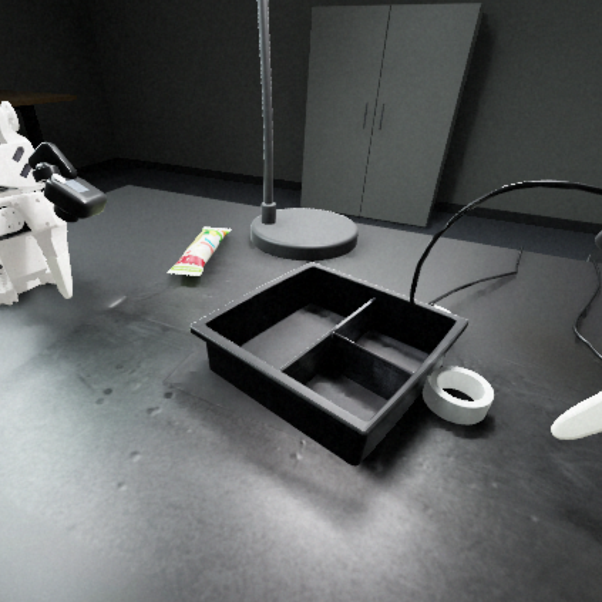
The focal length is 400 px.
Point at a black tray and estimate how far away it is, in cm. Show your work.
Pixel: (353, 375)
Opposite edges: (255, 288), (416, 398)
Span in the image = sqrt((416 - 255)**2 + (398 - 288)**2) = 195 px
True span ~ 17.0 cm
Depth = focal length * true span / span in the image = 400 * 17.0 / 195 = 34.9 cm
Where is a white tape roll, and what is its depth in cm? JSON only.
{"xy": [440, 403], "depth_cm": 30.4}
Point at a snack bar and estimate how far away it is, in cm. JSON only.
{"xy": [191, 261], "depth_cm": 48.5}
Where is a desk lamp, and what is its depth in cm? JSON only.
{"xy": [289, 228], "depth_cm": 57.4}
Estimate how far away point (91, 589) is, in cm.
20.7
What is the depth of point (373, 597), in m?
0.206
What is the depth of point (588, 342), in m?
0.381
